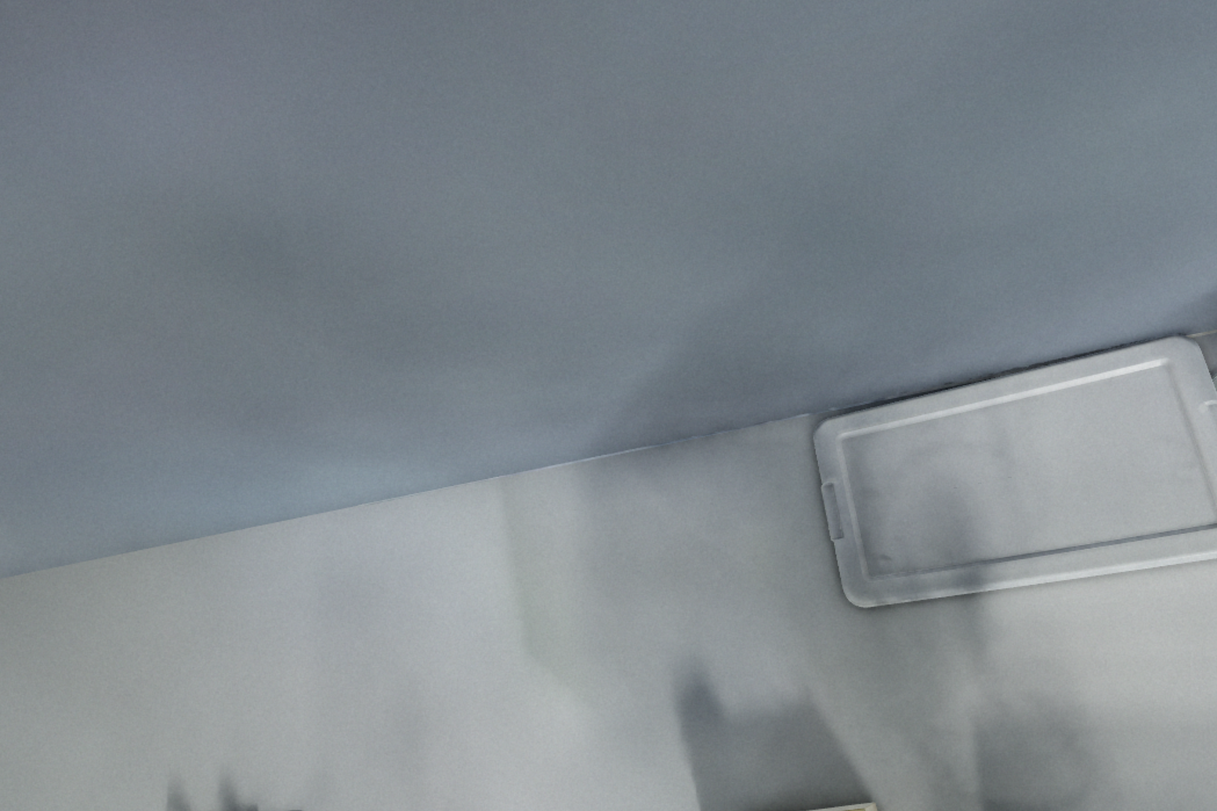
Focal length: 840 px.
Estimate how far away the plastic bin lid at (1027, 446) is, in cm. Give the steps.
True size ≈ 20.1 cm
Opposite edges: (1010, 373), (1060, 581)
Size in the image = sqrt((1060 - 1010)^2 + (581 - 373)^2) = 214 px
Depth = focal length * true size / size in the image = 840 * 20.1 / 214 = 78.9 cm
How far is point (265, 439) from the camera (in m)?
0.936
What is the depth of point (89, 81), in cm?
43.4
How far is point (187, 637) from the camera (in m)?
1.310
